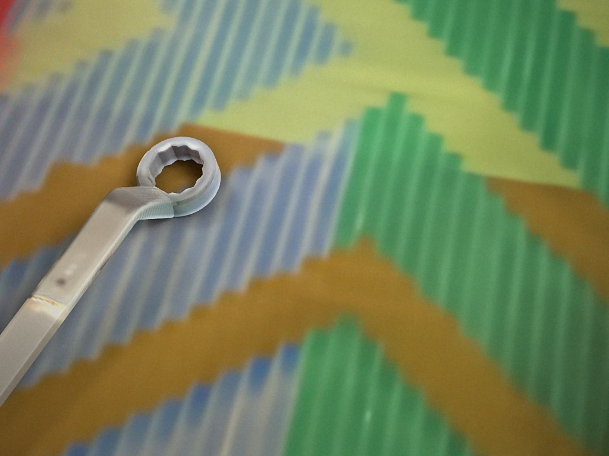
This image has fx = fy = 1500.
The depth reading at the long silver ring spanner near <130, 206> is 54 centimeters.
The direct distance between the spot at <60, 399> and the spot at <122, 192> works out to 8 centimeters.
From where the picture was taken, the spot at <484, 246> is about 57 centimeters away.
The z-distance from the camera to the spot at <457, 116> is 61 centimeters.
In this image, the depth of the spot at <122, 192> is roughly 55 centimeters.
